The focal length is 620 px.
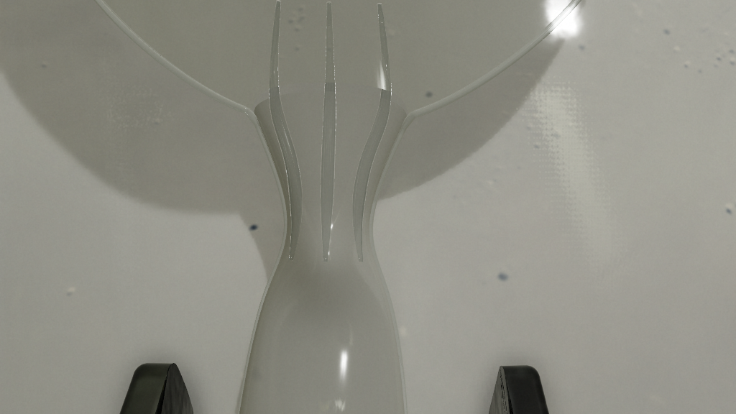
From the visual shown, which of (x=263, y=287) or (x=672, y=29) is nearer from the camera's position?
(x=263, y=287)

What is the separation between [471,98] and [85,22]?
10.5cm

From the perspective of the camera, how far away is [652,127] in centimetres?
16.0

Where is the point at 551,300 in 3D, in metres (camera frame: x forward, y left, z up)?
(0.144, -0.043, -0.022)

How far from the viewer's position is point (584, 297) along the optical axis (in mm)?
145

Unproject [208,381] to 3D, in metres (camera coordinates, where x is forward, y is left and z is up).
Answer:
(0.137, 0.035, -0.038)

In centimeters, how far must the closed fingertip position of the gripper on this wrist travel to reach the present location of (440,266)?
3.6

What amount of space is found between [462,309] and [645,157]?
6.2 cm

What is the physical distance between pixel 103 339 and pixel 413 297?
0.232 feet

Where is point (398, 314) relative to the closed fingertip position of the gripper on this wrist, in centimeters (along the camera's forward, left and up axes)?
(1.6, -1.3, 0.8)

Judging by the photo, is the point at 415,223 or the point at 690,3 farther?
the point at 690,3

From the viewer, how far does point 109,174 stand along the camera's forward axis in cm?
15.2

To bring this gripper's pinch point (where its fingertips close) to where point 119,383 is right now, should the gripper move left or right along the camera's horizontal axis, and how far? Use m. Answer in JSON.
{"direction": "left", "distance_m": 0.049}

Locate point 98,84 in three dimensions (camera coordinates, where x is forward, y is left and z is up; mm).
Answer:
(160, 70, 32)

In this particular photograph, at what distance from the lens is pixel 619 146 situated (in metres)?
0.16

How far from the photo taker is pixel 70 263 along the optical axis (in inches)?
5.69

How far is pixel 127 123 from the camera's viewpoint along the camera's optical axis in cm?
15.7

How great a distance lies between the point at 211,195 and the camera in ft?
0.49

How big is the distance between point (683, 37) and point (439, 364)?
4.41 inches

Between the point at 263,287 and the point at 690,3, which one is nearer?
the point at 263,287

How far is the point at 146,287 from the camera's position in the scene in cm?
14.3

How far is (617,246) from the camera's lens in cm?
14.9

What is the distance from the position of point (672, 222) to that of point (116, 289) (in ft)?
0.44
